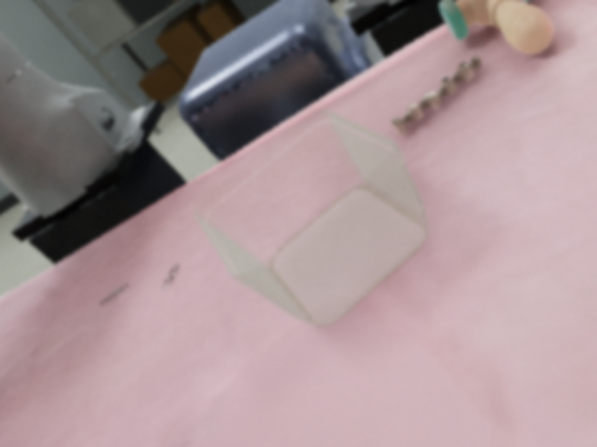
Who's closer to the camera, the spot at pixel (420, 31) or the clear plastic container near (300, 199)? clear plastic container near (300, 199)
From the camera, how far is the spot at pixel (238, 88), in m? Digits only. 0.868
Report the depth value at the spot at pixel (298, 82). In m, please. Digits only. 0.856
the camera and the spot at pixel (195, 78) more than 0.4 m apart? Yes.
Depth check: is the spot at pixel (420, 20) in front of the spot at pixel (31, 118) from the camera's point of view? Yes.
